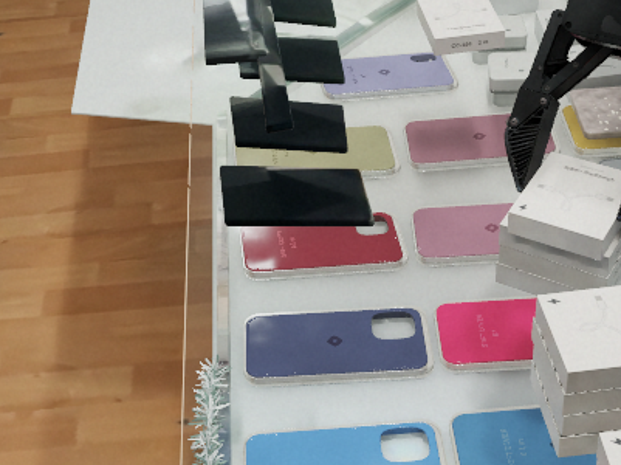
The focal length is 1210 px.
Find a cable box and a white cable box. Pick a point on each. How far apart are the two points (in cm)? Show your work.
Cable box: at (578, 442), depth ≈ 75.3 cm
White cable box: at (552, 206), depth ≈ 84.4 cm
Offset in the image plane ≈ 14.2 cm
Depth offset = 84.4 - 75.3 = 9.1 cm
Distance = √(offset in the image plane² + depth offset²) = √(14.2² + 9.1²) = 16.9 cm
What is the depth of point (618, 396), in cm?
73.2
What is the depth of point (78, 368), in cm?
220.5
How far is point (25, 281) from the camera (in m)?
2.409
